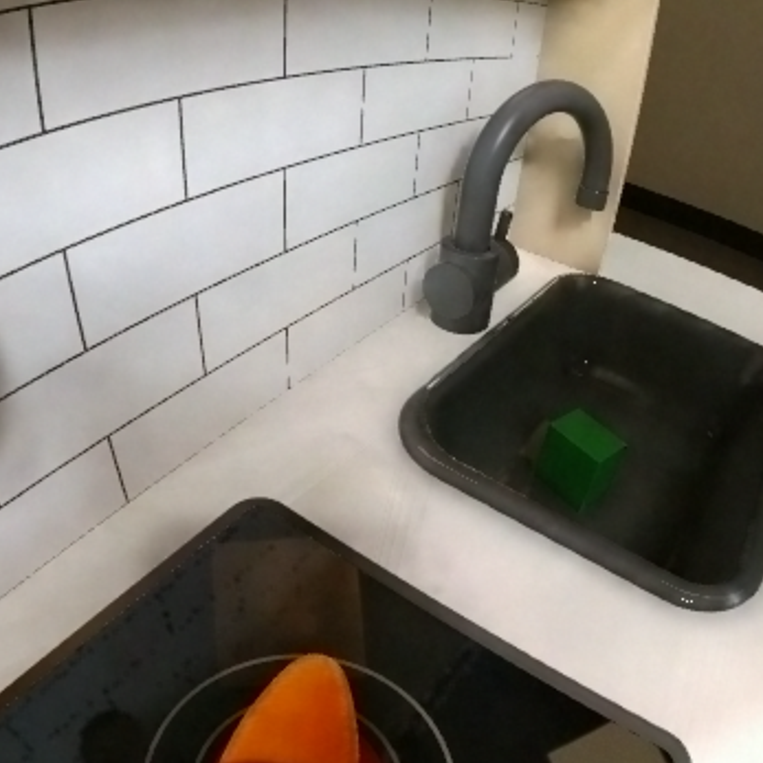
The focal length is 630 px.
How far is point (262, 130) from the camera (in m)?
0.21
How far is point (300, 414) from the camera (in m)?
0.29
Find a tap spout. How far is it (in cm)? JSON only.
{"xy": [537, 97], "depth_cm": 28.2}
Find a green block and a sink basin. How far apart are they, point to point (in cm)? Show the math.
Green block: at (596, 451), depth ≈ 30.9 cm
Sink basin: at (638, 374), depth ≈ 41.0 cm
Offset across the image ≈ 8.9 cm
Depth offset = 41.0 - 30.9 = 10.1 cm
Total distance = √(offset across the image² + depth offset²) = √(8.9² + 10.1²) = 13.5 cm
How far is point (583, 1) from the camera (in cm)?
31.4
